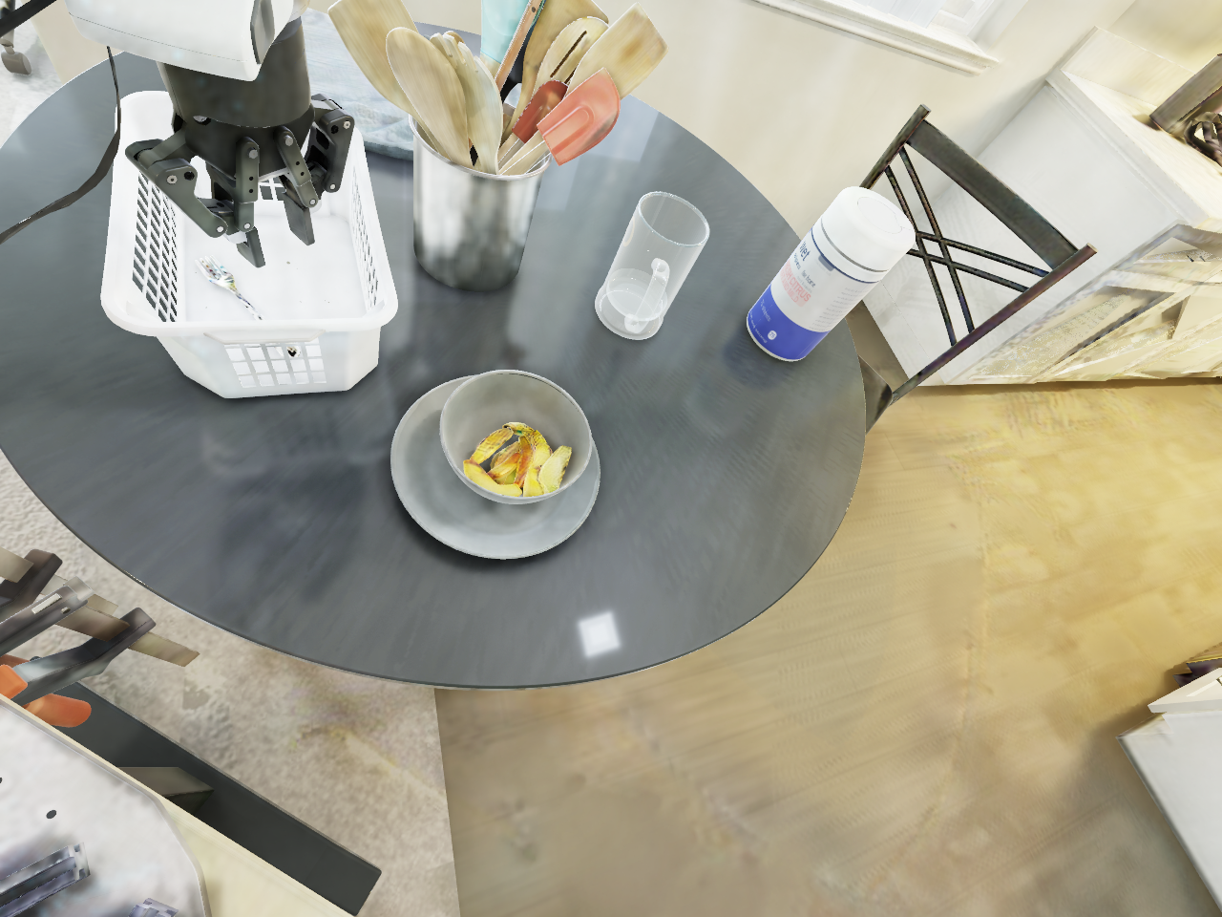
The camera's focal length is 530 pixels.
**Question:** Looking at the white blue canister, how wide is it, in centimetres?
**Answer:** 11

**Question:** Looking at the clear mug, how wide is it, in centimetres?
**Answer:** 8

**Question:** Give me the range from the camera to the silver utensil holder near (x=485, y=234). In centimetres, please.
**Answer:** 57

**Question:** Which has the lower depth value, the black chair near (x=1008, y=205) or the white blue canister?
**Answer:** white blue canister

**Question:** How far away does the clear mug sit from the point where this was shot, in centimetres?
**Answer:** 59

**Question:** Compute the real length of the clear mug. In centimetres, please.
**Answer:** 17

